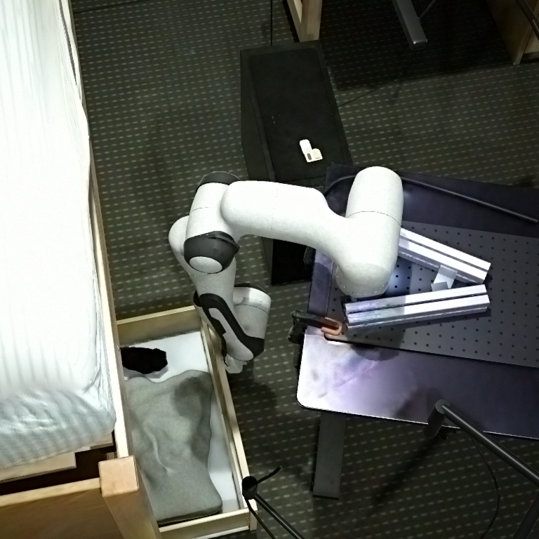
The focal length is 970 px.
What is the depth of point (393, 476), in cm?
265.5
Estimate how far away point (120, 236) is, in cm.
298.8
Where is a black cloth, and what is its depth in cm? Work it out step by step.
Pixel: (142, 362)
Endpoints: (142, 374), (144, 347)
Apparent size = √((144 − 142)² + (374 − 347)²) = 27 px
Actual size ≈ 7.4 cm
Distance from the camera = focal length × actual size ÷ apparent size = 970 × 7.4 ÷ 27 = 265.9 cm
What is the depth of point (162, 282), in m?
2.917
